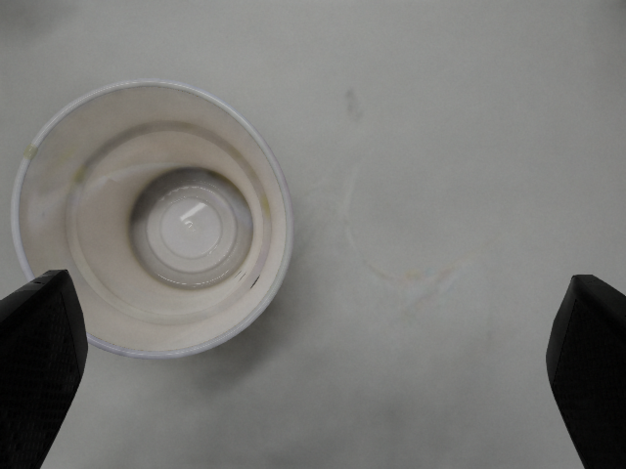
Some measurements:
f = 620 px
How far from the camera would you say the point at (503, 7) is?
Options: 10.3 in | 5.5 in
10.3 in

So how far away from us is the point at (145, 69) in this picture?
Options: 5.1 in | 9.8 in
9.8 in

Let me know the depth of the white cup @ (177, 247).
Options: 9.4 in | 15.5 in
9.4 in

Estimate the distance that separates the white cup @ (177, 247) and the point at (145, 69).
Options: 5.9 in | 2.9 in
2.9 in

distance from camera to the point at (376, 233)?
Options: 19.2 in | 10.0 in
10.0 in

Check: the point at (95, 80) nearer than 20 in to camera?
Options: No | Yes
Yes

